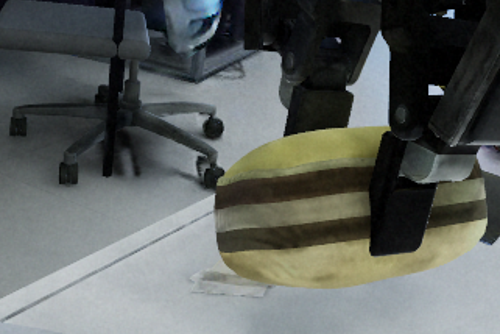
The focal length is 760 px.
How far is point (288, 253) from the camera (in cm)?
20.9
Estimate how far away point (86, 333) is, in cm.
23.9
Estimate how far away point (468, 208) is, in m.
0.241
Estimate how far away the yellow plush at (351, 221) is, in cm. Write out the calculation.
Actual size: about 4.6 cm
Edges: (341, 128), (358, 285)
Size in the image = sqrt((358 - 341)^2 + (285 - 128)^2) = 158 px
Depth = focal length * actual size / size in the image = 760 * 4.6 / 158 = 22.1 cm
